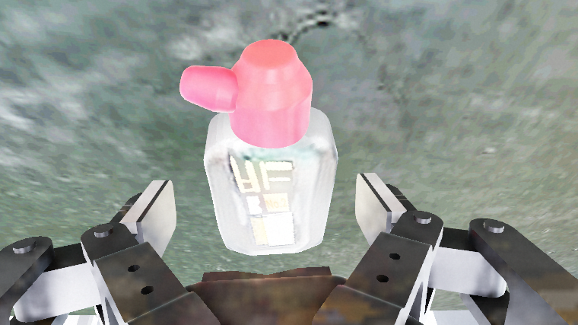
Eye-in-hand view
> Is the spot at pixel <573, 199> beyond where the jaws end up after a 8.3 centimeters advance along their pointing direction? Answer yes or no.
No.
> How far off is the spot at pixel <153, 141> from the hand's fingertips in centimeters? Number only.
5.5
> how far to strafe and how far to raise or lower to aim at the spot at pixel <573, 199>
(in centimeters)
right: 18.3 / down: 2.7
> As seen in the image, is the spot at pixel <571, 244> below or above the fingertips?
Below.
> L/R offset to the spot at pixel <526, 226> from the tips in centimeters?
right: 17.2
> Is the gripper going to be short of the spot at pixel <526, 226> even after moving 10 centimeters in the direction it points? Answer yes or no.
No.
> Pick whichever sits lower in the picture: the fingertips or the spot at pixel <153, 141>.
The fingertips.
